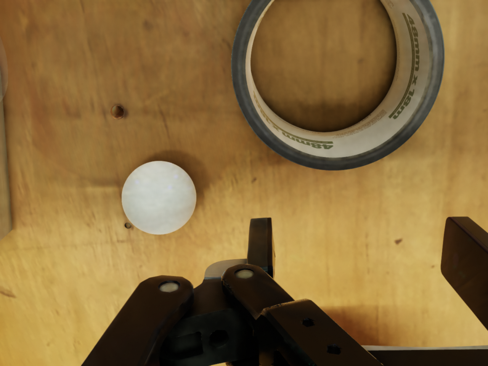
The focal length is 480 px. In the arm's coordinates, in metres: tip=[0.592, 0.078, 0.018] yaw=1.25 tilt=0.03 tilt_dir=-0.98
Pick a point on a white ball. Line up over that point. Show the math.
White ball: pixel (150, 189)
Going straight down, the gripper lands at: (322, 150)
Gap right in the image ≈ -0.089 m
Gap up in the image ≈ -0.008 m
Image right, in the arm's axes = (cos(yaw), sin(yaw)) = (cos(1.25), sin(1.25)) = (0.315, 0.949)
Image up, in the arm's axes = (-sin(yaw), cos(yaw)) = (-0.949, 0.315)
Move = gap right · image right + gap up · image up = -0.089 · (0.315, 0.949) + (-0.008) · (-0.949, 0.315) = (-0.020, -0.087) m
Goal = tip + move = (0.592, 0.078) + (-0.020, -0.087) = (0.572, -0.009) m
Distance to move = √((-0.020)² + (-0.087)²) = 0.089 m
Lined up to begin with (within 0.02 m)? 0.089 ≥ 0.02, so no
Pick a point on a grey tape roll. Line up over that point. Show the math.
Grey tape roll: pixel (415, 73)
Going straight down, the gripper lands at: (322, 150)
Gap right in the image ≈ 0.038 m
Gap up in the image ≈ 0.045 m
Image right, in the arm's axes = (cos(yaw), sin(yaw)) = (cos(1.25), sin(1.25)) = (0.315, 0.949)
Image up, in the arm's axes = (-sin(yaw), cos(yaw)) = (-0.949, 0.315)
Move = gap right · image right + gap up · image up = 0.038 · (0.315, 0.949) + 0.045 · (-0.949, 0.315) = (-0.031, 0.050) m
Goal = tip + move = (0.592, 0.078) + (-0.031, 0.050) = (0.561, 0.128) m
Distance to move = √((-0.031)² + 0.050²) = 0.059 m
Lined up to begin with (within 0.02 m)? 0.059 ≥ 0.02, so no
